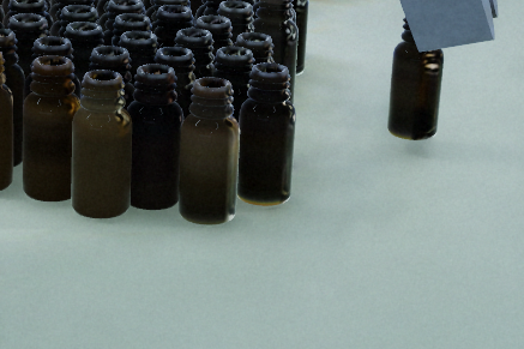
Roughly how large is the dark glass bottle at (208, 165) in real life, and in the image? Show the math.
Physical size ≈ 6.0 cm
Opposite edges: (206, 224), (213, 76)
Size in the image = √((213 - 206)² + (224 - 76)²) = 148 px
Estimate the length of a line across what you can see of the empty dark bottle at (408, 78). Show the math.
Physical size ≈ 2.3 cm
Opposite edges: (390, 77), (441, 82)
Size in the image = √((441 - 390)² + (82 - 77)²) = 51 px
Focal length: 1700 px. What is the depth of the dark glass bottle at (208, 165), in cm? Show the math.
Depth = focal length × physical size / size in the image = 1700 × 6.0 / 148 = 68.9 cm
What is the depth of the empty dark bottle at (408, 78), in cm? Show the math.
Depth = focal length × physical size / size in the image = 1700 × 2.3 / 51 = 76.7 cm
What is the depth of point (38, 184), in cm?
69.9
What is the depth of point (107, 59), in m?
0.704
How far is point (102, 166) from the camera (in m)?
0.683
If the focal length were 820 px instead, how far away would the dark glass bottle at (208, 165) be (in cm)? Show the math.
Depth = focal length × physical size / size in the image = 820 × 6.0 / 148 = 33.2 cm
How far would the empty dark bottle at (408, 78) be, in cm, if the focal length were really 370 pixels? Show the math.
Depth = focal length × physical size / size in the image = 370 × 2.3 / 51 = 16.7 cm
